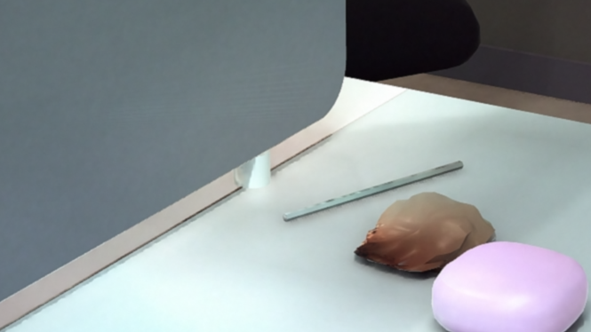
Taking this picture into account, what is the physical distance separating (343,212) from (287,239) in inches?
2.05

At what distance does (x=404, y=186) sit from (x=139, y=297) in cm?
22.2

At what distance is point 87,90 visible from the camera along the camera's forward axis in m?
1.146

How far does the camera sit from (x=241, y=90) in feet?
4.199

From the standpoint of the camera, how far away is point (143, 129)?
3.931ft

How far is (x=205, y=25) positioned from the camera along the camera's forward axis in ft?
4.049

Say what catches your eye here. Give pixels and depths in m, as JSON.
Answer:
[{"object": "pink rounded block", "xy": [513, 307], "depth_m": 1.090}, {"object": "pencil", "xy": [319, 209], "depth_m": 1.277}]

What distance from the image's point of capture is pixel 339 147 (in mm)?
1381

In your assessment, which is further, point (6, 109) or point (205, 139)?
point (205, 139)

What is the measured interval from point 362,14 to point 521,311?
1.704m

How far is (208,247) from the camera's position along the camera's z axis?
1.232 m

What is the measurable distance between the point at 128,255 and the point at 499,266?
0.749 ft

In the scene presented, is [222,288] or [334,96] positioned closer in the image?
[222,288]

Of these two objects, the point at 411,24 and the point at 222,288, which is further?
the point at 411,24

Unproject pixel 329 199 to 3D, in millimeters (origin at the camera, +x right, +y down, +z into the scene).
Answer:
(21, 20, 1299)

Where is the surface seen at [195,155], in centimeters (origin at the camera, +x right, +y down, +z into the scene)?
(-5.9, -0.6, 124.9)

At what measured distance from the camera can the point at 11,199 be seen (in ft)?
3.627

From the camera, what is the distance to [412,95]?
4.842ft
